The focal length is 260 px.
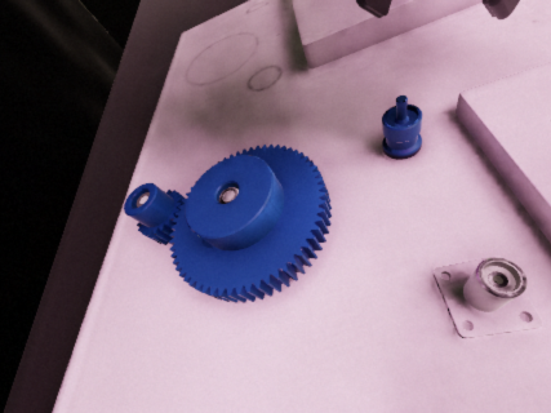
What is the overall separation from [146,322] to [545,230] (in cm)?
12.8

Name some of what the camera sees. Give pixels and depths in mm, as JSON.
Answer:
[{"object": "large blue gear", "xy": [254, 265], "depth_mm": 82}, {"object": "blue small gear", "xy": [147, 217], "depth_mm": 104}, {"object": "blue short peg", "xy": [396, 133], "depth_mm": 83}]

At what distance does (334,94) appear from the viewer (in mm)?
126

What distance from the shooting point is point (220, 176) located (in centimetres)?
9.4

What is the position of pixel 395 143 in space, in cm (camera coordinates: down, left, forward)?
(-2.2, -4.2, 8.8)

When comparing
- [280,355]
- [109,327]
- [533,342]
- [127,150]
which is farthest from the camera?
[127,150]

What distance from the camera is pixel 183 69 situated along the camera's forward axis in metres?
0.214

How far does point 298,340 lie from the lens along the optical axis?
75 mm

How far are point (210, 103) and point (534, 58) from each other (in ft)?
0.520

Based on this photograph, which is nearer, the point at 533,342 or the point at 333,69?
the point at 533,342

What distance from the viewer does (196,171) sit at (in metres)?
0.136

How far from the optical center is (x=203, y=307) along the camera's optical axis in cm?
9.3

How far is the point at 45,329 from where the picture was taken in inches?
5.02

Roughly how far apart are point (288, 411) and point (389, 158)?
0.086m

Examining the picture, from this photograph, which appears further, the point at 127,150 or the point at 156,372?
the point at 127,150

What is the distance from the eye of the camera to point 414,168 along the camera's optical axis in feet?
0.289

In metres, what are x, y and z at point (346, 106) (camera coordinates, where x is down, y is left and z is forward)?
(-0.046, -0.033, 0.118)

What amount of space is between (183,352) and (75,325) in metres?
0.068
